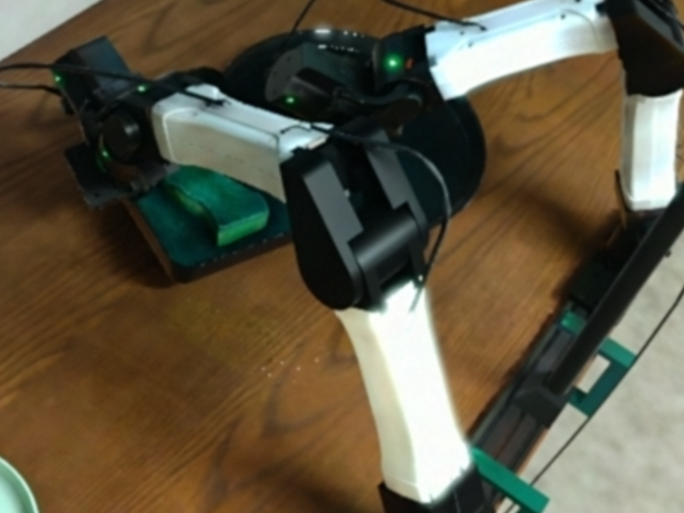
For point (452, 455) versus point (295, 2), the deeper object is point (295, 2).
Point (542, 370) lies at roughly 1.24 m from the camera.
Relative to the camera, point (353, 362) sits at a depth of 1.22 m.
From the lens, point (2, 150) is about 1.29 m away.
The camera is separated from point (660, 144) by 1.15 m.
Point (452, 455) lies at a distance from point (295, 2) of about 0.83 m.
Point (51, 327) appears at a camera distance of 1.16 m.
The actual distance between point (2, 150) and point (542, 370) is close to 0.68 m.
